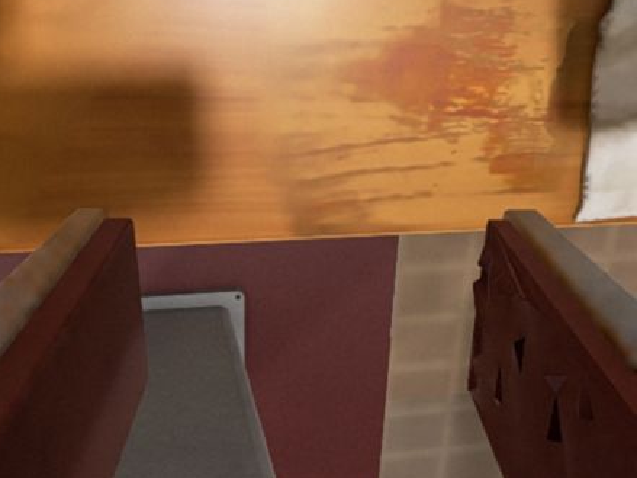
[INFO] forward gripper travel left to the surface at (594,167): 23.2 cm
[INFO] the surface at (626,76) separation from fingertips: 27.5 cm
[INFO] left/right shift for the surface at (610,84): right by 13.7 cm
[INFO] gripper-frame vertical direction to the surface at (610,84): down
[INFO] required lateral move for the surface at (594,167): right
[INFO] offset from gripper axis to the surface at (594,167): right by 13.7 cm / down by 5.1 cm
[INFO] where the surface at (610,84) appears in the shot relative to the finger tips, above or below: above
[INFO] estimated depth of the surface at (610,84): 29.0 cm
